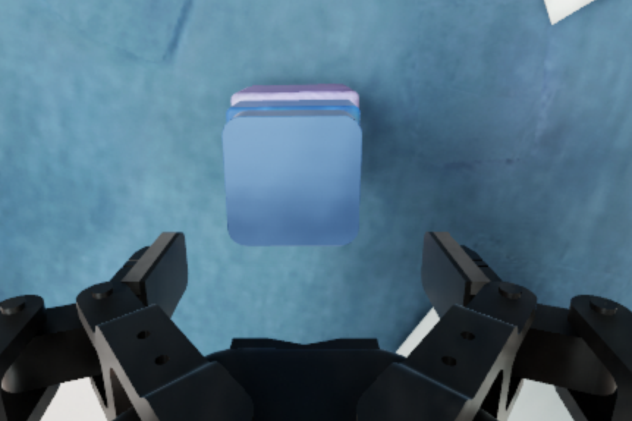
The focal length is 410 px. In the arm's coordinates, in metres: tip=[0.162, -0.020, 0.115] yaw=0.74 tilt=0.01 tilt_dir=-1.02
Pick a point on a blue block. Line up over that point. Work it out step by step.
Blue block: at (296, 200)
Going straight down, the gripper lands at: (303, 217)
Error right in the image ≈ -0.003 m
Error up in the image ≈ 0.008 m
Image right, in the arm's axes = (cos(yaw), sin(yaw)) = (cos(0.74), sin(0.74)) = (0.738, 0.674)
Image up, in the arm's axes = (-sin(yaw), cos(yaw)) = (-0.674, 0.738)
Move = error right * image right + error up * image up = -0.003 * (0.738, 0.674) + 0.008 * (-0.674, 0.738) = (-0.008, 0.004) m
Goal = tip + move = (0.162, -0.020) + (-0.008, 0.004) = (0.154, -0.016) m
Length of the move = sqrt((-0.008)^2 + 0.004^2) = 0.009 m
Lined up to begin with (within 0.02 m)? 0.009 < 0.02, so yes
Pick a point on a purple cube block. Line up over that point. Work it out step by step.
Purple cube block: at (345, 94)
Going straight down, the gripper lands at: (303, 217)
Error right in the image ≈ 0.023 m
Error up in the image ≈ 0.050 m
Image right, in the arm's axes = (cos(yaw), sin(yaw)) = (cos(0.74), sin(0.74)) = (0.738, 0.674)
Image up, in the arm's axes = (-sin(yaw), cos(yaw)) = (-0.674, 0.738)
Move = error right * image right + error up * image up = 0.023 * (0.738, 0.674) + 0.050 * (-0.674, 0.738) = (-0.017, 0.052) m
Goal = tip + move = (0.162, -0.020) + (-0.017, 0.052) = (0.145, 0.032) m
Length of the move = sqrt((-0.017)^2 + 0.052^2) = 0.055 m
Lined up to begin with (within 0.02 m)? 0.055 >= 0.02, so no
